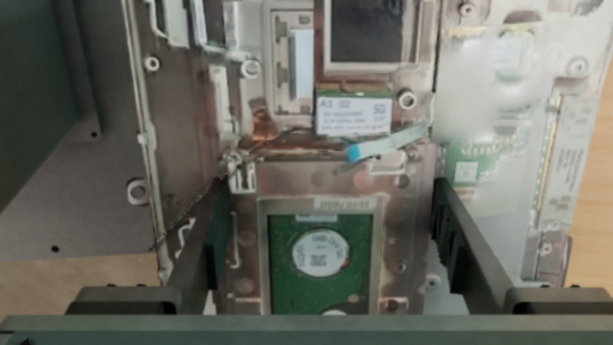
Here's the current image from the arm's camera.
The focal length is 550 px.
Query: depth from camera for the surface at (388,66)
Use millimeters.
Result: 206 mm.
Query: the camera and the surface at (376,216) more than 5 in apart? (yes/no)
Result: Yes.
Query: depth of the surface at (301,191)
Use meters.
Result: 0.215 m.
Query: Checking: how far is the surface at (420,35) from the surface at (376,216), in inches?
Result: 2.9 in.
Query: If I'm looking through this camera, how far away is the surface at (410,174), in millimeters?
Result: 212 mm.
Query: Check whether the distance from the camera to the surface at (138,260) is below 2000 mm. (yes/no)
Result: Yes.
